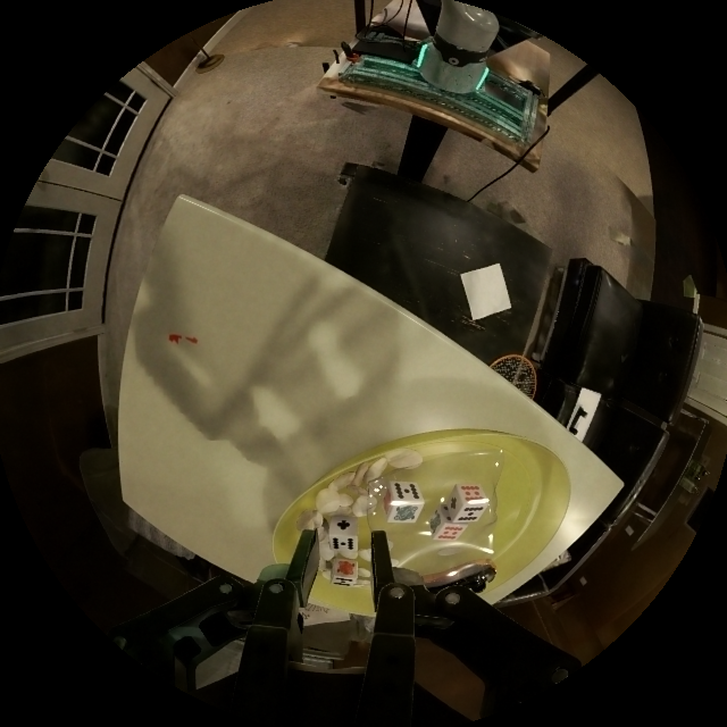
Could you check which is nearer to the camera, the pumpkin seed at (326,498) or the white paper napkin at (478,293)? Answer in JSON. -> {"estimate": "pumpkin seed"}
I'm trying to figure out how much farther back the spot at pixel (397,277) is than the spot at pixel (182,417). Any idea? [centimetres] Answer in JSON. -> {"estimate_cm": 68.3}
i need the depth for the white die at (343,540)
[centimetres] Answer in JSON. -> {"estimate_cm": 11.4}
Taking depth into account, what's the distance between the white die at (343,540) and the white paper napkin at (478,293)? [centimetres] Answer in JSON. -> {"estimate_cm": 87.1}
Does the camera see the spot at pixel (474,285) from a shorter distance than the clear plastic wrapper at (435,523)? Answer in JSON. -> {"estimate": false}
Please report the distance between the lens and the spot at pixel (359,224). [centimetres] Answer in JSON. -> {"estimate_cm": 75.4}
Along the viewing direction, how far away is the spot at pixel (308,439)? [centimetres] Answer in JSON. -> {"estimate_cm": 11.8}
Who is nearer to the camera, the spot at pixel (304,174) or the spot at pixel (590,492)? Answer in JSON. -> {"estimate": "spot at pixel (590,492)"}
